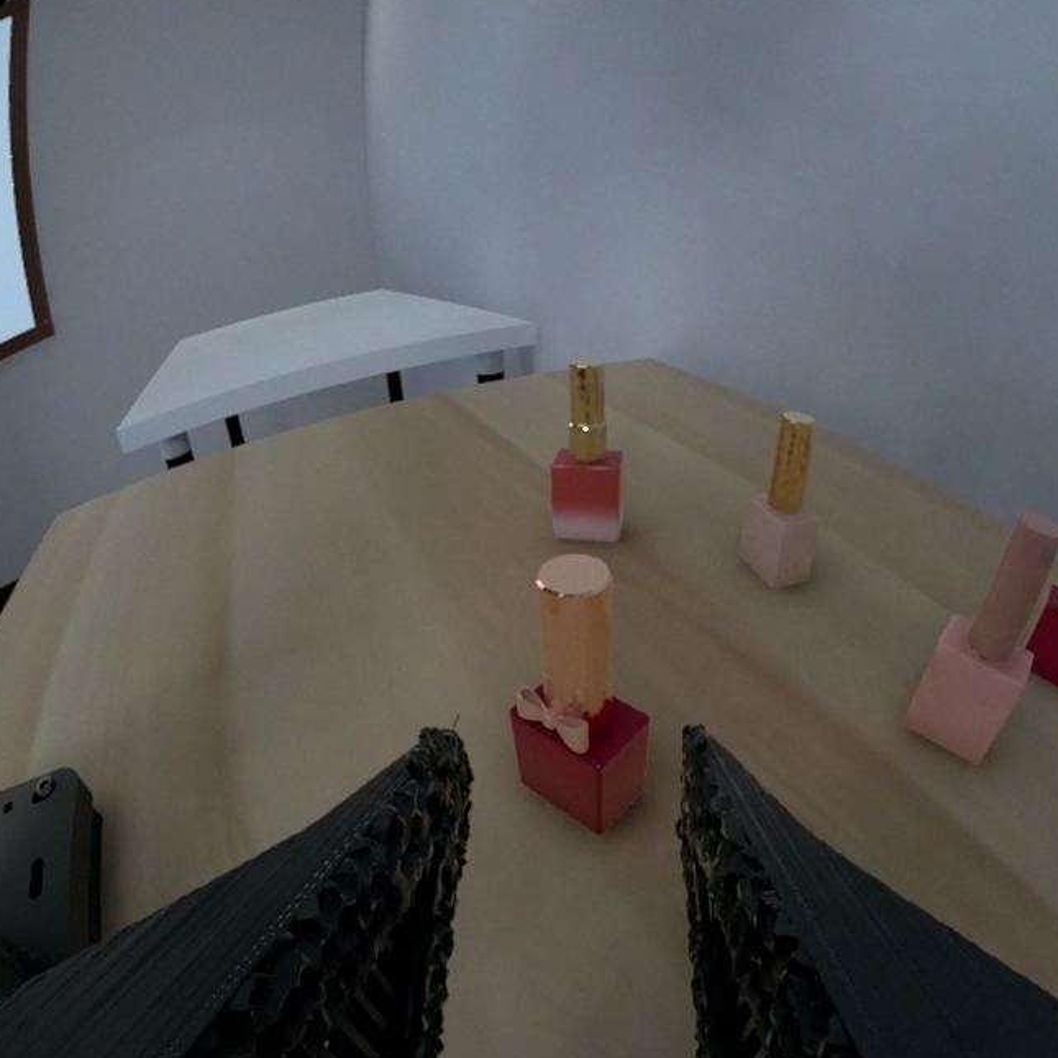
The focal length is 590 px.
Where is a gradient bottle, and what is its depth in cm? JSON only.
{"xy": [586, 510], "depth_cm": 27.1}
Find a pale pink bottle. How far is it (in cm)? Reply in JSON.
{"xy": [776, 551], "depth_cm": 24.1}
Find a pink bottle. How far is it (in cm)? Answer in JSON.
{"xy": [963, 683], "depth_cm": 16.3}
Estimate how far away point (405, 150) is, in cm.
107.8
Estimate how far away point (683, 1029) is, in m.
0.11
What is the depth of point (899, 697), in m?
0.20
